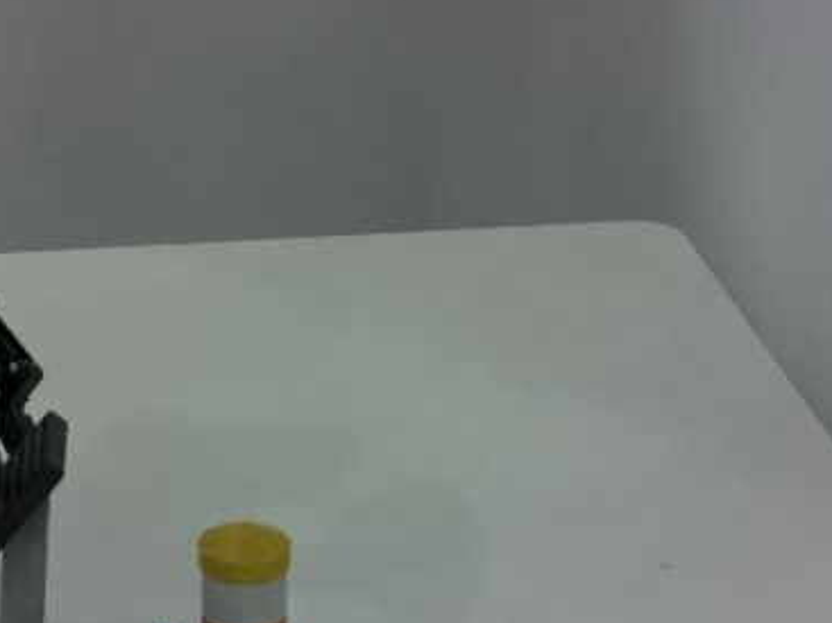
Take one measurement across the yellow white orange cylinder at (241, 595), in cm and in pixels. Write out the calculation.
Real size ≈ 2.7 cm
Edge pixels: (201, 595), (287, 595)
Apparent size = 287 − 201 = 86 px
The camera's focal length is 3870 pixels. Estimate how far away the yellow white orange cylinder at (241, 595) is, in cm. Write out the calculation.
Distance from the camera = focal length × real size / apparent size = 3870 × 2.7 / 86 = 121.5 cm
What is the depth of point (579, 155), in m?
1.928
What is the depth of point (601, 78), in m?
1.895
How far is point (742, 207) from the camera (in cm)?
173.7
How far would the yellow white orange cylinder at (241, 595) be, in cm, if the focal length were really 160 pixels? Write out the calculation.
Distance from the camera = focal length × real size / apparent size = 160 × 2.7 / 86 = 5.0 cm
